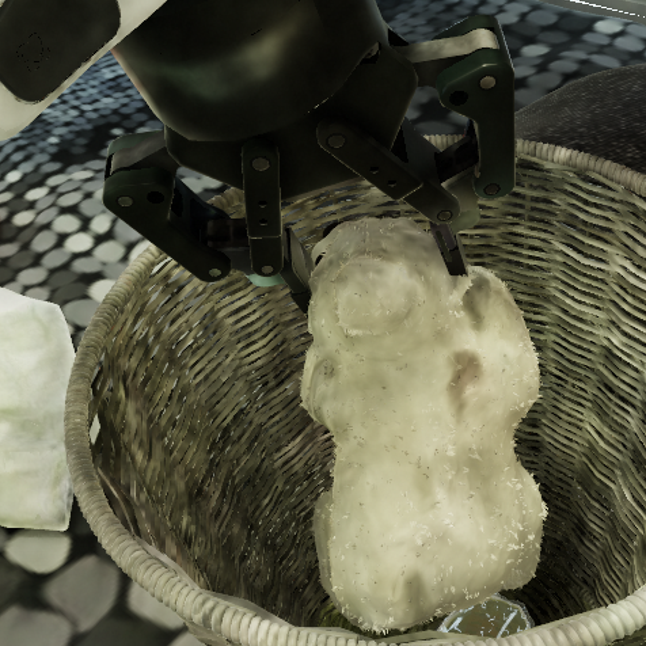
What's the distance to point [472, 581] from the camera position? Use millimeters. Leave out the unit. 351
How much distance separates the camera from point [315, 175]? Use millimeters. Leave out the unit. 297
Is the plush toy seen at [437, 444] less than 600 millimeters out from the lens? Yes or no? Yes.
